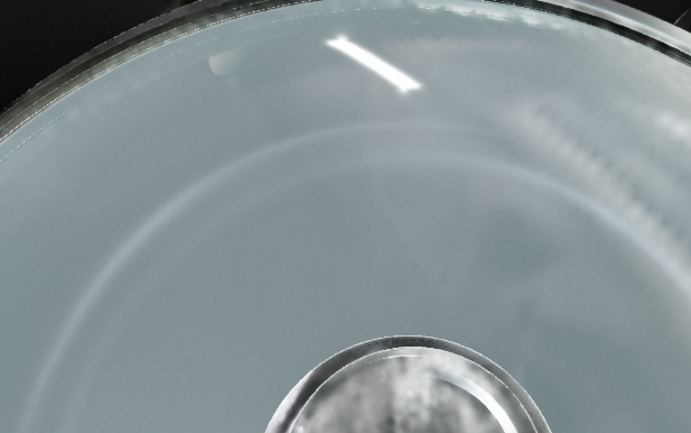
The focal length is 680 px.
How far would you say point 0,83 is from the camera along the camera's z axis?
0.28m

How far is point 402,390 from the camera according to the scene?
3.92 inches

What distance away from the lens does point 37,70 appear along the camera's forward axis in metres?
0.28

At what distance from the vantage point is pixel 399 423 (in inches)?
3.84

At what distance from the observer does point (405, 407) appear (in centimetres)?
9.9

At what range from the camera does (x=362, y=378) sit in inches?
3.96

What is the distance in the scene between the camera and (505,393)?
3.88 inches

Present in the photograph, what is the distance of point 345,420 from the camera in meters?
0.10

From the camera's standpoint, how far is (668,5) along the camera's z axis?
284 millimetres
